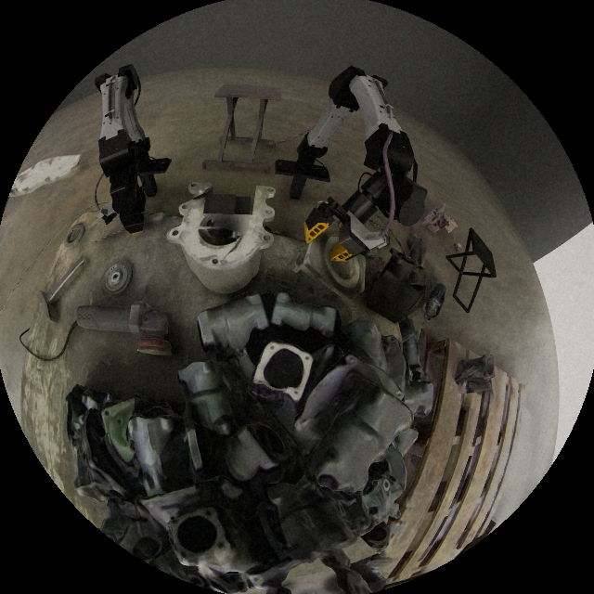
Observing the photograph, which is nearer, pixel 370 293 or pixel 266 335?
pixel 266 335

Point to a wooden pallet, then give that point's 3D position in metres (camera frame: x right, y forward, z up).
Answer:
[459,411], at (0.597, 0.527, -0.420)

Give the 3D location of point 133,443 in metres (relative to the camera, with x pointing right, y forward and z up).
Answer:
(-0.263, 0.205, -0.234)

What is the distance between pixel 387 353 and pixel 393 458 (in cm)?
22.6

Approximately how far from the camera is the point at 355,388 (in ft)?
0.862

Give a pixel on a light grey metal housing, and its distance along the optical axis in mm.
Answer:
(218,240), 356 mm

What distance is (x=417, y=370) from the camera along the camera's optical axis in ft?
1.922

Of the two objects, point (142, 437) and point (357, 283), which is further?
point (357, 283)

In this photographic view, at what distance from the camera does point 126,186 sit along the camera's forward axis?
0.928 feet

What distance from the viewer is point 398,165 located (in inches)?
11.35

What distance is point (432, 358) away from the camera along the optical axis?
688 millimetres

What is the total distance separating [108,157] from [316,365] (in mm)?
571

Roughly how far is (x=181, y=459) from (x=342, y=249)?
0.467m

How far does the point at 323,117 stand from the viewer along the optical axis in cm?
43.6

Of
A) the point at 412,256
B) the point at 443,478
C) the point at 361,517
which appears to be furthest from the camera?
the point at 412,256

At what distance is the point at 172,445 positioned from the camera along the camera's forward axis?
0.702 ft

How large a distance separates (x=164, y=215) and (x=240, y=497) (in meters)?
0.663

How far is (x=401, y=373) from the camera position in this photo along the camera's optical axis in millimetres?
377

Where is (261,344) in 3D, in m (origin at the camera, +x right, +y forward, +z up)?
(-0.067, 0.383, -0.089)
